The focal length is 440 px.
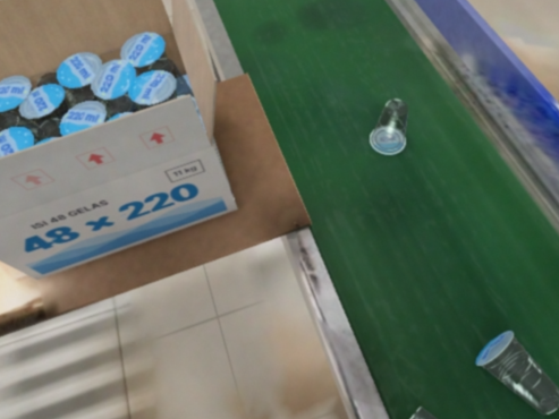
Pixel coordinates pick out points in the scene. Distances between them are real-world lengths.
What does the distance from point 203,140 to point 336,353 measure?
321mm

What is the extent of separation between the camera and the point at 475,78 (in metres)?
0.78

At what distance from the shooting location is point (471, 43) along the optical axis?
0.76m

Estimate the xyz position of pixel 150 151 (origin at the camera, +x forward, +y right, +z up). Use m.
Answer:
(0.473, -0.143, 0.065)

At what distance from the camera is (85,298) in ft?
2.04

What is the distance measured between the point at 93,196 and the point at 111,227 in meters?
0.08

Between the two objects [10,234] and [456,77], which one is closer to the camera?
[10,234]

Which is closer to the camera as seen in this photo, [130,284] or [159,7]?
[159,7]

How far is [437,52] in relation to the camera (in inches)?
32.71

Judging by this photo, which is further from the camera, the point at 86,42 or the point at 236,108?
the point at 236,108

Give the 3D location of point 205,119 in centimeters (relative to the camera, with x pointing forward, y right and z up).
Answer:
(50.2, -8.7, 10.6)

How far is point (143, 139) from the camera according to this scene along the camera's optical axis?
1.475 ft

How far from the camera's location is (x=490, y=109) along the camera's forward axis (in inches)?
29.52

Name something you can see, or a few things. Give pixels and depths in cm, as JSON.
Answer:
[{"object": "clear water cup", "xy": [394, 130], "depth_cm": 70.5}, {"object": "container", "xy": [57, 69], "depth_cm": 59.0}, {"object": "steel belt rail", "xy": [341, 361], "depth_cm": 57.1}]

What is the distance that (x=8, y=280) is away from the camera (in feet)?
2.11

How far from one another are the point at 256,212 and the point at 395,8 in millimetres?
568

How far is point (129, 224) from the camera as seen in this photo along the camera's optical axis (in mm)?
595

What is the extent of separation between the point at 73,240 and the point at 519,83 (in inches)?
27.73
